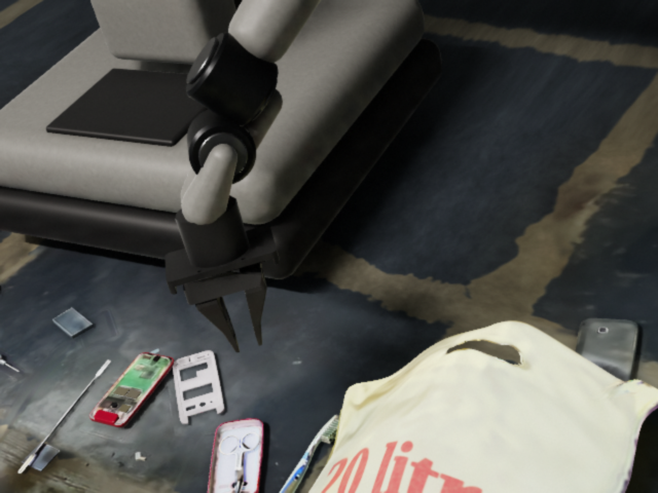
Operator: Quick one: the small silver scissors seen at (239, 453) nearer the lens than the thin grey slab seen at (75, 319)? Return a boolean.
Robot: true
Operator: does the red phone housing seen at (115, 402) sit further than 0.68 metres away from the lens
Return a boolean.
Robot: true
Operator: In terms of depth, which comes first from the camera: point (393, 349) or point (640, 98)?
Robot: point (393, 349)
Operator: How far apart, point to point, are the red phone housing seen at (115, 402) and the small silver scissors seen at (239, 453) in m?
Robot: about 0.18 metres
Operator: How far is point (440, 40) from where the picture was taken in m?
Robot: about 1.77 metres
Operator: How far is point (148, 109) from me, looking through this camera in m?
Robot: about 1.35 metres
Operator: So how far away from us is point (466, 416) in this picture in m?
Robot: about 0.97 metres
